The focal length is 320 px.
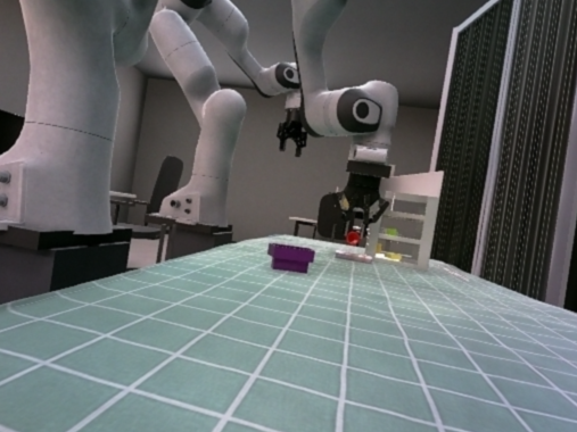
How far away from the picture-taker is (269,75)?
114.6cm

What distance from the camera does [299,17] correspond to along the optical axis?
613 millimetres

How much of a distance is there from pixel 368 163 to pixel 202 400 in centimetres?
59.6

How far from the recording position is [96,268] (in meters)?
0.470

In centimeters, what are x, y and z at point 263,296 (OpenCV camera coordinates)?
(-2.5, 8.2, 32.8)

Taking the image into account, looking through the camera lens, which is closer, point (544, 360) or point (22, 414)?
point (22, 414)

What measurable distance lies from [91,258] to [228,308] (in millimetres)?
296

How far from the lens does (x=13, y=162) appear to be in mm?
418

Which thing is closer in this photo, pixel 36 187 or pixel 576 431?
pixel 576 431

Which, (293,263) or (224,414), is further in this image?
(293,263)

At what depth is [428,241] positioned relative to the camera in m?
0.767

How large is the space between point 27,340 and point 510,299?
0.643 m

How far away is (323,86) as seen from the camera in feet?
2.411

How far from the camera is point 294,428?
5.30 inches

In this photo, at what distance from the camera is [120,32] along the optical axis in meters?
0.482

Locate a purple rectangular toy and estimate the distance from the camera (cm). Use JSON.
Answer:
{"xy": [294, 255], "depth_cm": 47.4}

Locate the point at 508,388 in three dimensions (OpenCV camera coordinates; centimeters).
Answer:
(14.0, 11.0, 20.3)

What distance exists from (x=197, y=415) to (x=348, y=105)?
1.976 ft
